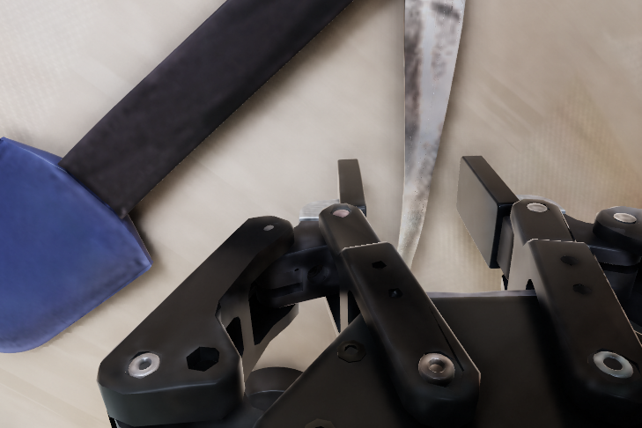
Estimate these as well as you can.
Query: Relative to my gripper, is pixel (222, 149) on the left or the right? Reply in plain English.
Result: Measured against the claw, pixel (222, 149) lies left.
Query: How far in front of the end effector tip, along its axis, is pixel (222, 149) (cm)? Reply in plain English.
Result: The along-axis distance from the fingertips to pixel (222, 149) works out to 1.3cm.
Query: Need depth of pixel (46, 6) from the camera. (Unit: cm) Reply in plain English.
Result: The distance from the camera to pixel (46, 6) is 16.0cm.
